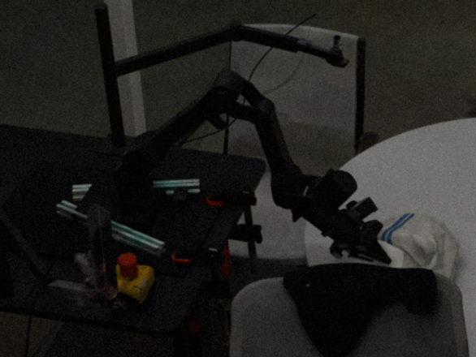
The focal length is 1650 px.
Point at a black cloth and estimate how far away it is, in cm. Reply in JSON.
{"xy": [327, 305], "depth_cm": 299.3}
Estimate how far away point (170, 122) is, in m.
3.262
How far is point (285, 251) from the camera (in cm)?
398.5
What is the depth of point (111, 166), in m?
3.605
